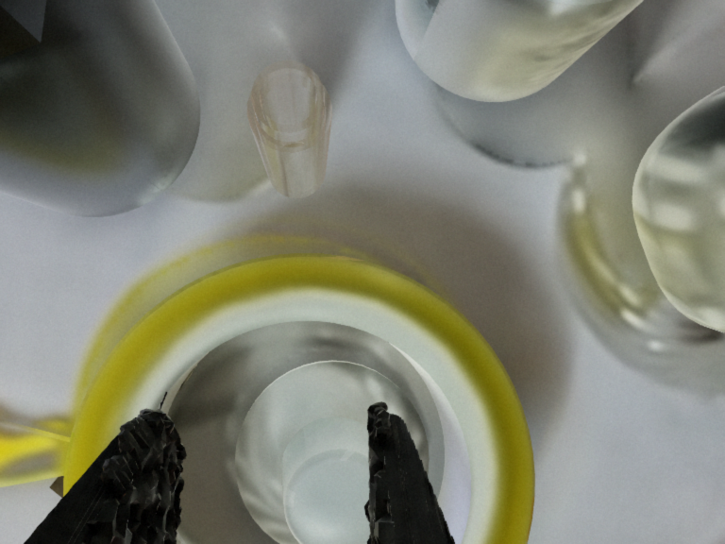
The distance between the camera and the yellow tape roll seen at (x=243, y=302) comes out to 17.5 centimetres.
Of the point at (x=87, y=21) and the clear vial seen at (x=277, y=110), the one in front from the camera's view is the point at (x=87, y=21).
Of the two, the point at (x=651, y=167) and the point at (x=103, y=84), the one nearest the camera is the point at (x=103, y=84).
In terms of distance to the camera, between the point at (x=376, y=378) and the point at (x=512, y=14) the larger belongs to the point at (x=376, y=378).
Along the camera's viewing axis, the point at (x=131, y=359) is 17.2 centimetres out.
The distance between the lens and the point at (x=23, y=103) is 10.8 centimetres.
From the yellow tape roll seen at (x=243, y=302) to the clear vial seen at (x=277, y=110) it is 4.7 centimetres.
